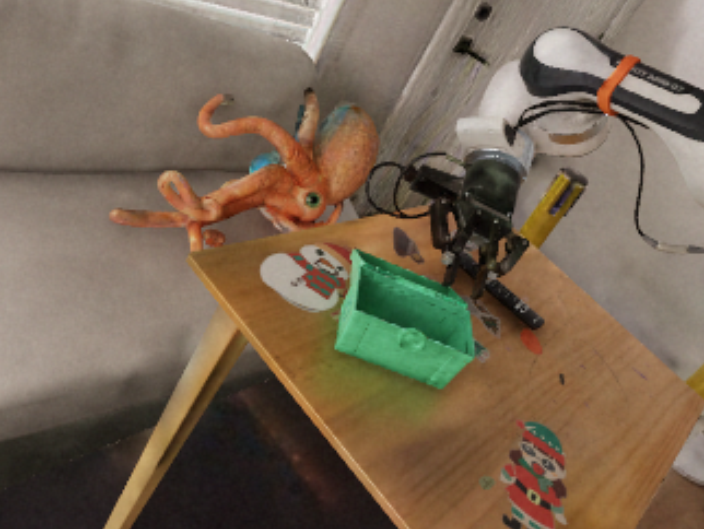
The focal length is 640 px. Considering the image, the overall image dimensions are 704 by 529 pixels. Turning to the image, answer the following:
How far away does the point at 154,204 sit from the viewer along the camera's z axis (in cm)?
156.4

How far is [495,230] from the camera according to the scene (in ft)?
2.565

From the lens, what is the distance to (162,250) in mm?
1460

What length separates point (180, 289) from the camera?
54.96 inches

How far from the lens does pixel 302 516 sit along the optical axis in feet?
3.731

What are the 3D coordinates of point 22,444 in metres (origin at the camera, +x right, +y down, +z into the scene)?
(-0.563, 0.310, 1.230)

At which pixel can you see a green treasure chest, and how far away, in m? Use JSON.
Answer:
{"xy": [438, 355], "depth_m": 0.670}

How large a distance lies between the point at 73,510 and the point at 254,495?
271 mm

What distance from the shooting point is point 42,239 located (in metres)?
1.342

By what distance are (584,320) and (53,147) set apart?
45.12 inches

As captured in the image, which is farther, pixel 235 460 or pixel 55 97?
pixel 55 97

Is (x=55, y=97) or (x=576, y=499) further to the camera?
(x=55, y=97)

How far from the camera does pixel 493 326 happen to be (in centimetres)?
83.4

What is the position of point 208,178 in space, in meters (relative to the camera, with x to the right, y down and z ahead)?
(-0.365, -0.232, 1.739)

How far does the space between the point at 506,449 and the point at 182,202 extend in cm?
100.0

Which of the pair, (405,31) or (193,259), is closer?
(193,259)

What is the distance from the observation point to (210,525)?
1.064 m

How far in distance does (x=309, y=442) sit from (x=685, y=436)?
2.233 ft
